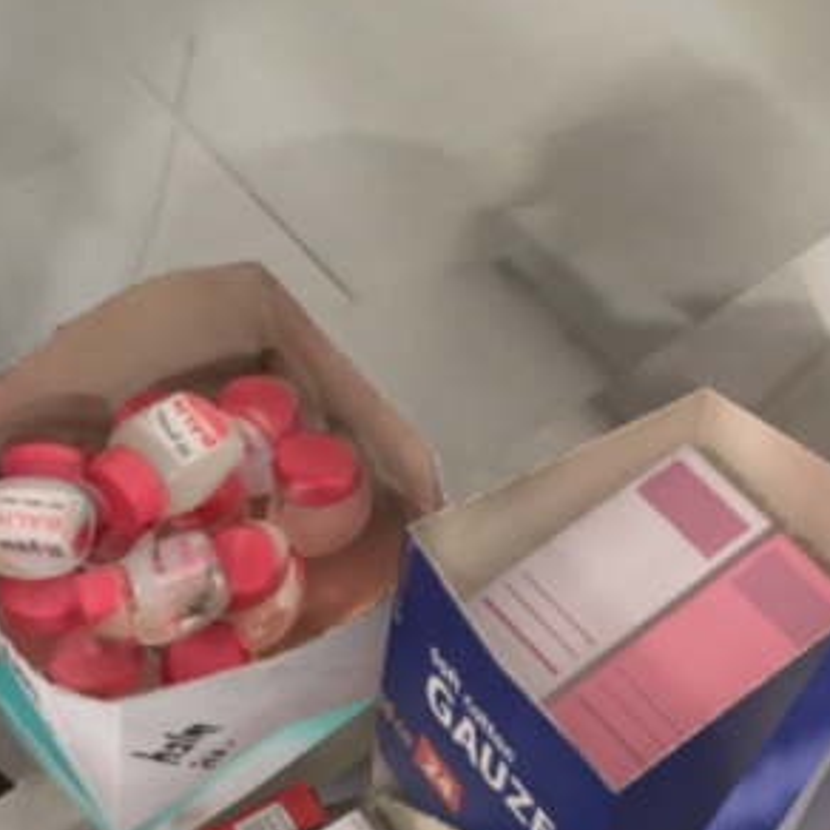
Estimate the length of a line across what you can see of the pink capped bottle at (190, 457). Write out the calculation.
True size ~ 3.9 cm
Endpoints: (142, 409), (218, 485)
Size in pixels = sqrt((218 - 142)**2 + (485 - 409)**2) = 107 px
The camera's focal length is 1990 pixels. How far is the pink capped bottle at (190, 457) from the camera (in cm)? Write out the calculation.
Distance = focal length * true size / size in pixels = 1990 * 3.9 / 107 = 72.5 cm
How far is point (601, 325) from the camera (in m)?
1.106
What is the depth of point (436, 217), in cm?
113.6
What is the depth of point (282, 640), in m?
0.768
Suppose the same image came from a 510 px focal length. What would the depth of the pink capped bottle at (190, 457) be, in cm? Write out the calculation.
Distance = focal length * true size / size in pixels = 510 * 3.9 / 107 = 18.6 cm
